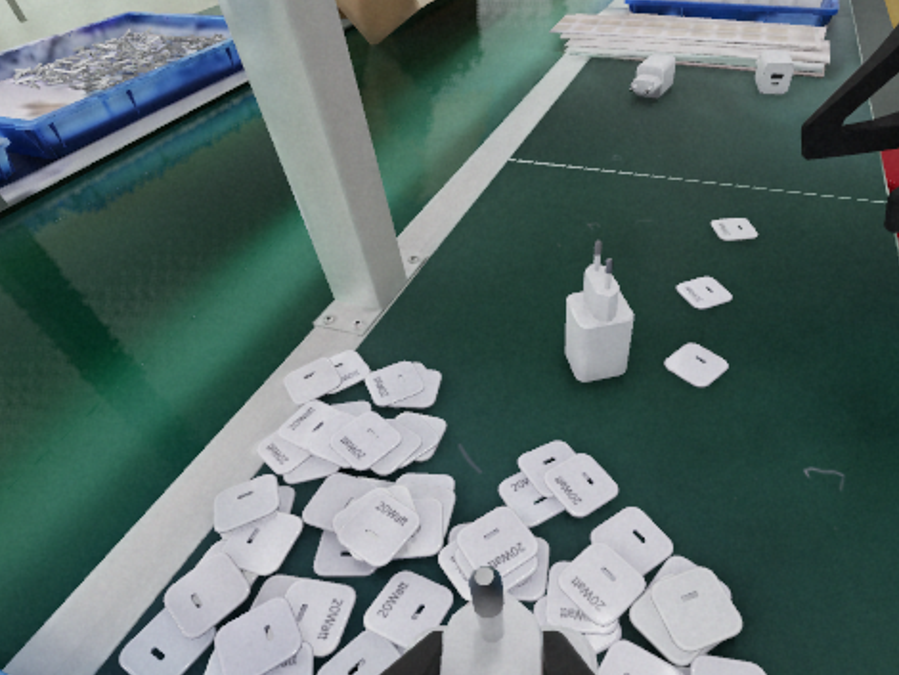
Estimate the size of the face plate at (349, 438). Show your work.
Physical size ≈ 3.1 cm
Edge pixels: (342, 458), (387, 422)
Size in the image = √((387 - 342)² + (458 - 422)²) = 58 px
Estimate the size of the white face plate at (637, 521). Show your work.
Physical size ≈ 3.1 cm
Edge pixels: (608, 518), (655, 565)
Size in the image = √((655 - 608)² + (565 - 518)²) = 66 px
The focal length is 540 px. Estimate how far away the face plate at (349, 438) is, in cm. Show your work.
Depth = focal length · physical size / size in the image = 540 · 3.1 / 58 = 28.9 cm
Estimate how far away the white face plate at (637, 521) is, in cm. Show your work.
Depth = focal length · physical size / size in the image = 540 · 3.1 / 66 = 25.4 cm
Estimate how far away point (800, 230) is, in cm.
43.7
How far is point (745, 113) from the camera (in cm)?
60.0
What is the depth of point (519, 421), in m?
0.311
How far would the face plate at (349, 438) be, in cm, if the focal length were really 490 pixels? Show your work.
Depth = focal length · physical size / size in the image = 490 · 3.1 / 58 = 26.2 cm
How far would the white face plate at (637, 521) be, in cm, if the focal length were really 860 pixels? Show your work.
Depth = focal length · physical size / size in the image = 860 · 3.1 / 66 = 40.4 cm
